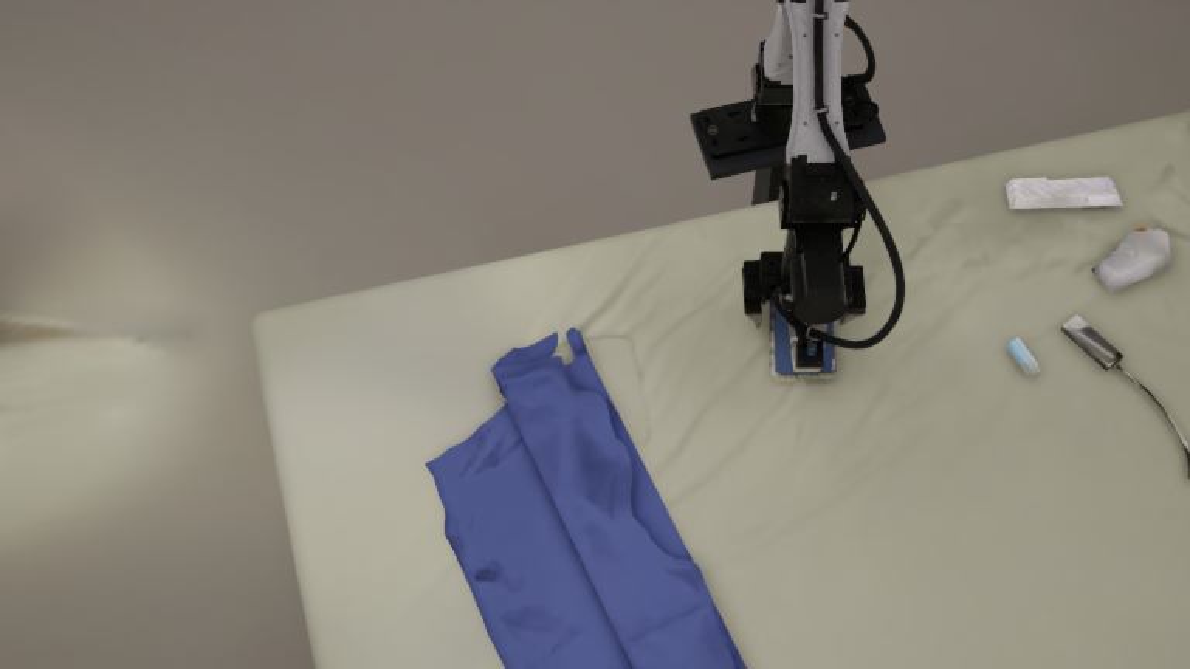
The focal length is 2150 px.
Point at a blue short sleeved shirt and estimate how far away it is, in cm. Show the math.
Position in the image: (625, 583)
Edges: (469, 588), (658, 494)
Apparent span = sqrt((658 - 469)**2 + (588 - 494)**2) = 211 px
True span ~ 23.4 cm
Depth = focal length * true span / apparent span = 2150 * 23.4 / 211 = 238.4 cm
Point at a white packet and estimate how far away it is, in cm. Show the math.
Position in the image: (1125, 259)
Edges: (1096, 275), (1169, 239)
Apparent span = sqrt((1169 - 1096)**2 + (275 - 239)**2) = 81 px
True span ~ 9.8 cm
Depth = focal length * true span / apparent span = 2150 * 9.8 / 81 = 260.1 cm
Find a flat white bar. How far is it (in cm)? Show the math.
Position in the image: (1040, 188)
Edges: (1007, 193), (1117, 191)
Apparent span = sqrt((1117 - 1007)**2 + (193 - 191)**2) = 110 px
True span ~ 13.1 cm
Depth = focal length * true span / apparent span = 2150 * 13.1 / 110 = 256.0 cm
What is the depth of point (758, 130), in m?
2.63
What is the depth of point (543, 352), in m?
2.48
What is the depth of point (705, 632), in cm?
228.5
